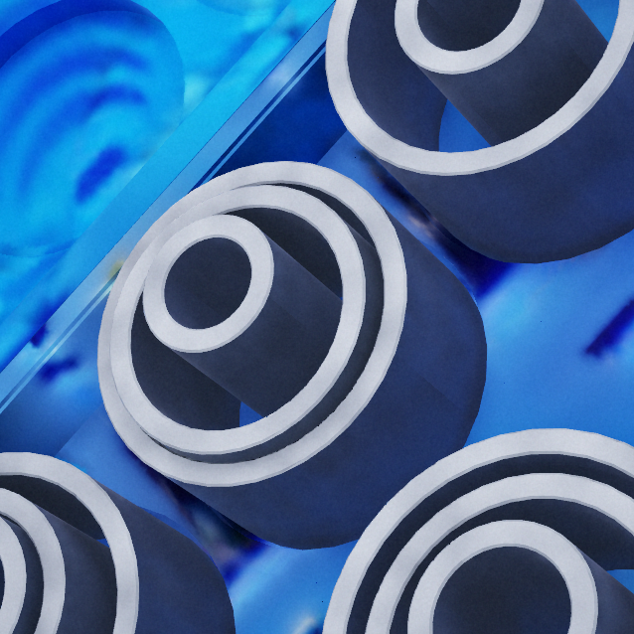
Compare the depth of the spot at column 590, row 582 and the spot at column 111, row 610; which is closer to the camera?
the spot at column 590, row 582
how far away is the spot at column 602, row 25 from the camera in this shot
61.4 centimeters
Report the depth value at the spot at column 200, row 223.
57.2 centimeters
If you measured straight from the spot at column 200, row 223 to the spot at column 590, row 582 with a ruler, what would you get?
13.1 centimeters
depth of the spot at column 252, row 195
57.6 centimeters
how far apart the spot at column 602, row 25 and the spot at column 252, row 195
10.1 centimeters
